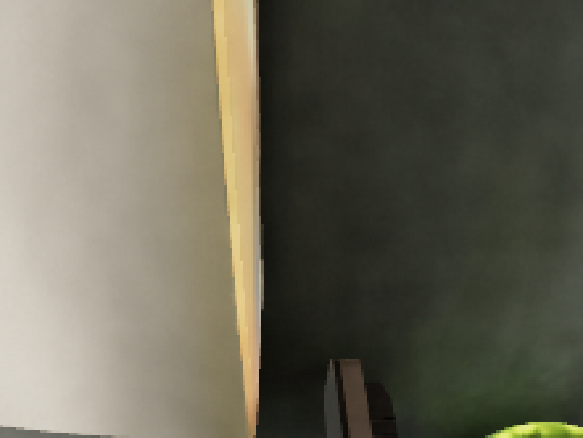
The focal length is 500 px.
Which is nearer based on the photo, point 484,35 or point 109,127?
point 109,127

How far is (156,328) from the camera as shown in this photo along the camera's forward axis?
73 millimetres

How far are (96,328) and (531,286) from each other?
10.9 centimetres

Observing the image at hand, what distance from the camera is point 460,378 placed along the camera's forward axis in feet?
0.448

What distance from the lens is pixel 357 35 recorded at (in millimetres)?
98

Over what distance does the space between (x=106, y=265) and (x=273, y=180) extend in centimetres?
5.0

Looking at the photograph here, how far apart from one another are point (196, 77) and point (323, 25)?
0.157 ft

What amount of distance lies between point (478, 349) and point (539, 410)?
42 mm

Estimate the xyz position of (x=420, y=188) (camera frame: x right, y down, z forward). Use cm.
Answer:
(3.0, -0.7, 11.2)

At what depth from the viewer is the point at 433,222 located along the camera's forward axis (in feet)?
0.380

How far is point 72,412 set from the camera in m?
0.080

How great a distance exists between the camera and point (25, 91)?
2.26 inches

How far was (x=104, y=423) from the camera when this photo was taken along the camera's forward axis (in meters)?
0.081

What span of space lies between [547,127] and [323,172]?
5.5 centimetres

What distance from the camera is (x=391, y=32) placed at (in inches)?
3.85

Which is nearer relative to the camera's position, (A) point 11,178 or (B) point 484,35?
(A) point 11,178

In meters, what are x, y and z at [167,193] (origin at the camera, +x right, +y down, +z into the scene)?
(-0.016, -0.003, 0.064)

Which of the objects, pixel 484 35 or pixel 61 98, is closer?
pixel 61 98

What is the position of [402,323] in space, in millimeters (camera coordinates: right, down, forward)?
(29, 27, 127)

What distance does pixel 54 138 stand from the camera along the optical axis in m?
0.060

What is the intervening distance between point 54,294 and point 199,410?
3.2cm
